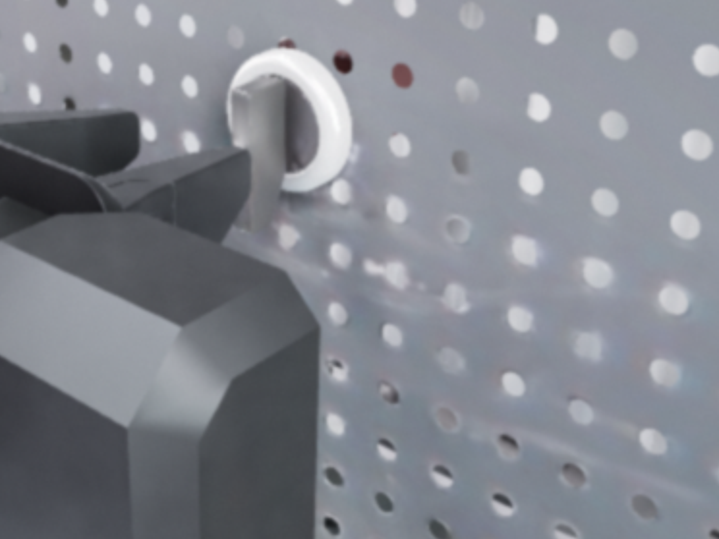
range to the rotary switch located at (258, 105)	279 mm
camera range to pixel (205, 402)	141 mm
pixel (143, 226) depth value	163 mm
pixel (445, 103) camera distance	269 mm
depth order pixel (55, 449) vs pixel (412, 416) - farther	pixel (412, 416)
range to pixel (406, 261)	291 mm
